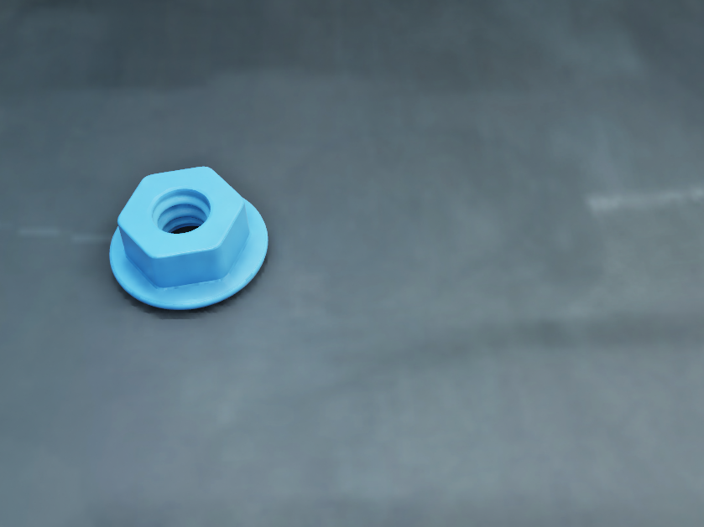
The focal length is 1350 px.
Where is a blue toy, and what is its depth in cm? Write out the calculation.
Pixel: (162, 283)
Edge pixels: (135, 298), (233, 189)
Size in the image = sqrt((233 - 135)^2 + (298 - 189)^2) = 147 px
Physical size: about 3.1 cm
Depth = focal length * physical size / size in the image = 1350 * 3.1 / 147 = 28.5 cm
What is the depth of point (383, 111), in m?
0.318
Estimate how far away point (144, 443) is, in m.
0.263
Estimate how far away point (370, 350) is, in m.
0.272
